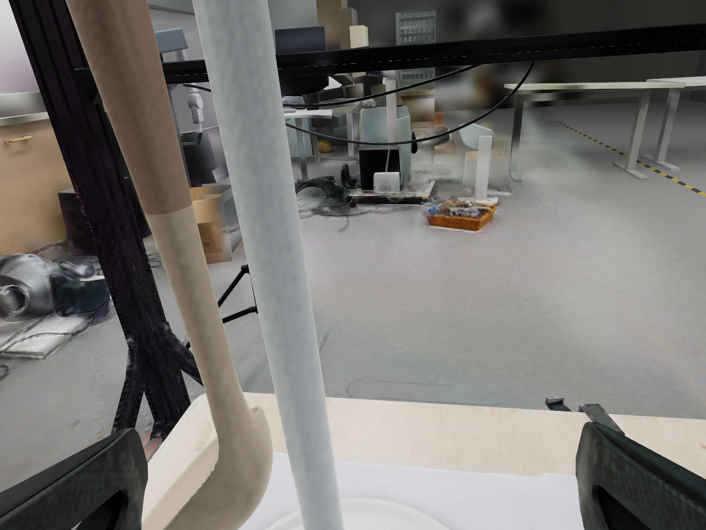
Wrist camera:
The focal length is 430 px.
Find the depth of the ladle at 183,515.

17.6 centimeters

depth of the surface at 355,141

95.3 centimeters

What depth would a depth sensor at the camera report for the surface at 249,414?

19.6 centimeters

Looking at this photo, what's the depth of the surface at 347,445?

44.4 centimeters

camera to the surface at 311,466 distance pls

17.6 centimeters

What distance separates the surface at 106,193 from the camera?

102.3 centimeters

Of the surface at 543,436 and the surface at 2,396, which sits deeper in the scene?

the surface at 2,396

